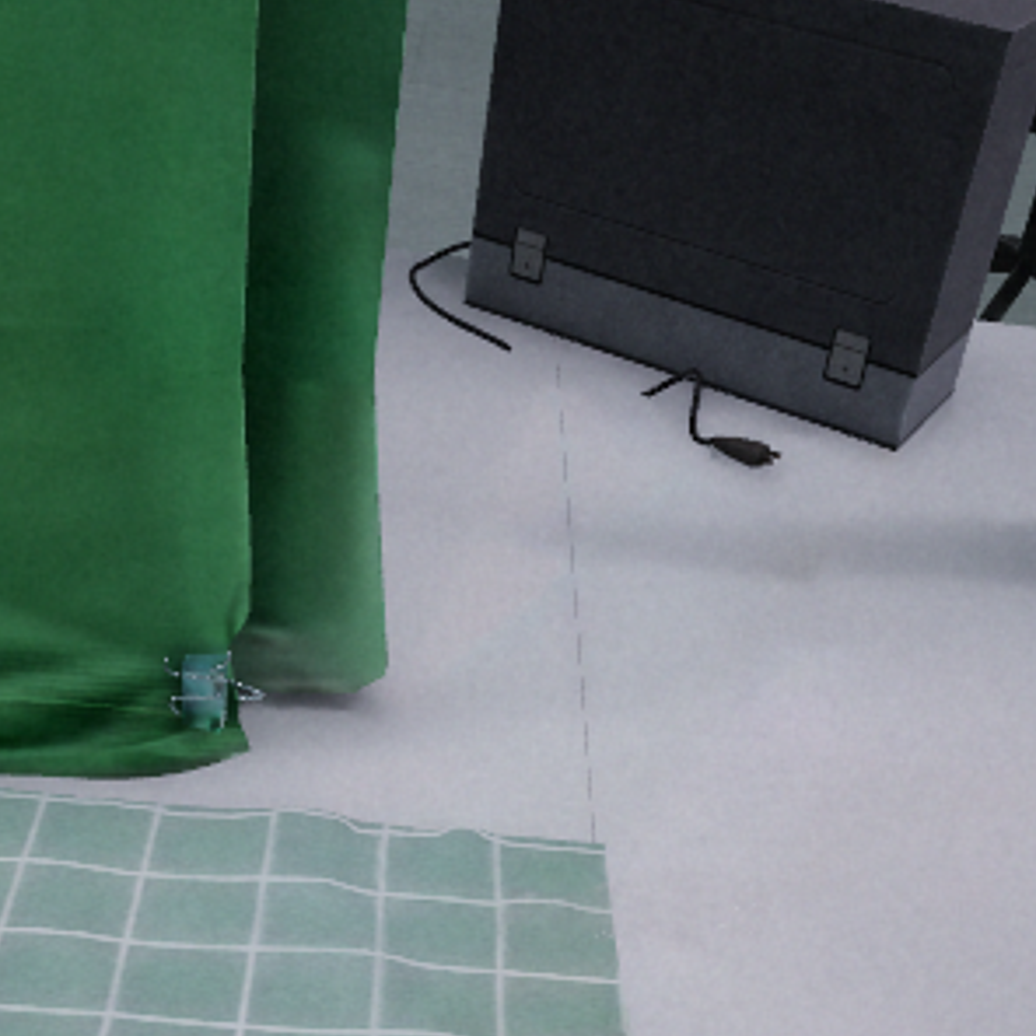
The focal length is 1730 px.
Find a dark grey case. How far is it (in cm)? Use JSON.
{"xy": [785, 187], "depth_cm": 106.2}
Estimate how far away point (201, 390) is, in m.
0.66
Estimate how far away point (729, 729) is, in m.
0.81
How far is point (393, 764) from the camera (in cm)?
76.0
